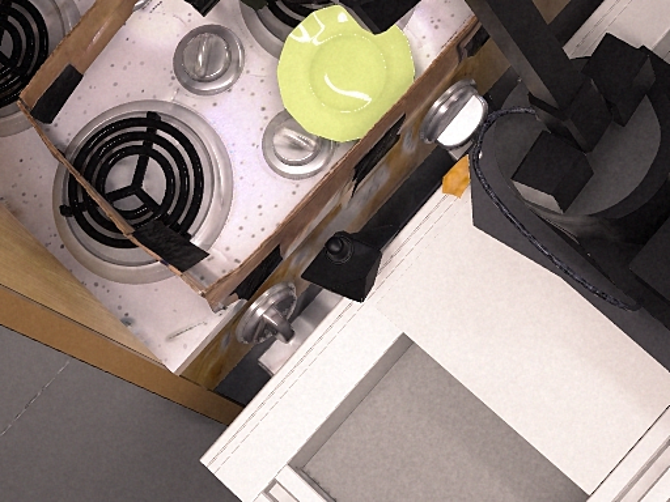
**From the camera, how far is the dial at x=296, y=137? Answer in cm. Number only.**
119.3

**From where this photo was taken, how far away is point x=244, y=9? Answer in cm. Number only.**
123.7

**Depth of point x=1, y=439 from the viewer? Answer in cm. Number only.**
107.1

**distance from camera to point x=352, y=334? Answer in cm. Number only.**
115.8

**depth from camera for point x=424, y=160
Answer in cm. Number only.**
129.4

